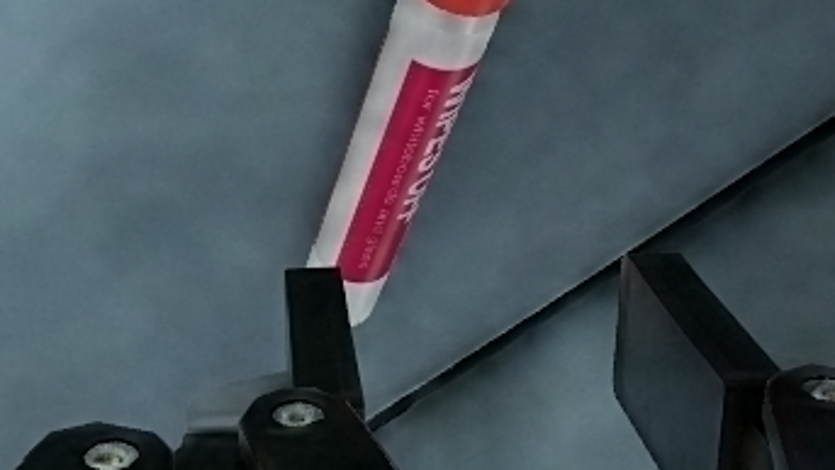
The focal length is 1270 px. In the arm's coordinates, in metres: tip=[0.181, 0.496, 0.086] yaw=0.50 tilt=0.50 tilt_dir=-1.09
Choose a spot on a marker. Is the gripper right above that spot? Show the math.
Marker: pixel (371, 210)
Spot straight below the gripper: (428, 38)
Error right in the picture ≈ -0.007 m
Error up in the picture ≈ -0.045 m
Picture right, in the arm's axes = (cos(yaw), sin(yaw)) = (cos(0.50), sin(0.50)) = (0.878, 0.479)
Picture up, in the arm's axes = (-sin(yaw), cos(yaw)) = (-0.479, 0.878)
Move = error right · picture right + error up · picture up = -0.007 · (0.878, 0.479) + (-0.045) · (-0.479, 0.878) = (0.015, -0.043) m
Target = tip + move = (0.181, 0.496) + (0.015, -0.043) = (0.196, 0.453) m
Length of the move = √(0.015² + (-0.043)²) = 0.046 m
Lined up (within 0.02 m)? 0.046 ≥ 0.02, so no
